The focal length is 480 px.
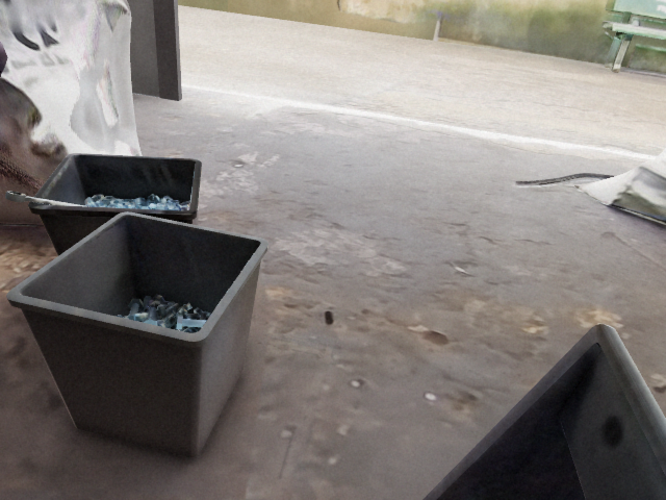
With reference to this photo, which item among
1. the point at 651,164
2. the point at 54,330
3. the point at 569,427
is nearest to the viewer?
the point at 569,427

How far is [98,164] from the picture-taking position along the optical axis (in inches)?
18.86

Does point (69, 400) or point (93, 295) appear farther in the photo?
point (93, 295)

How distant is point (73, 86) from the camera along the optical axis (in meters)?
0.54

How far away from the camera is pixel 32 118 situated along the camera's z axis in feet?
1.68

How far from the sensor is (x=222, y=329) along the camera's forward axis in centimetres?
31.9

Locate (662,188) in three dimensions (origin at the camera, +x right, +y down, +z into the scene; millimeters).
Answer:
(544, -102, 793)

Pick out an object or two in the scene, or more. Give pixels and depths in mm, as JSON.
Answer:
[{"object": "silver spanner", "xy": [9, 196], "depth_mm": 366}, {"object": "dark grey cord", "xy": [554, 181], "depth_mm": 945}]

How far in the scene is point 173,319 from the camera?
390 millimetres

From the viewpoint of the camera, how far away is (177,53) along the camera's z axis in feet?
3.68

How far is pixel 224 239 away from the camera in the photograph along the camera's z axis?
38.0 cm

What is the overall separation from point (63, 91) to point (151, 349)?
0.38m

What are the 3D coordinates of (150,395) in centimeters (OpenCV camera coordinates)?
(-12.0, 9.5, 31.5)

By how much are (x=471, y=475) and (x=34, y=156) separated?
0.55 metres

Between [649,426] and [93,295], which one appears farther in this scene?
[93,295]

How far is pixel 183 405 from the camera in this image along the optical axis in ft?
1.03

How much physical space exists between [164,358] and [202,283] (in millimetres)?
118

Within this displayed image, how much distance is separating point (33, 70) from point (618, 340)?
0.58 metres
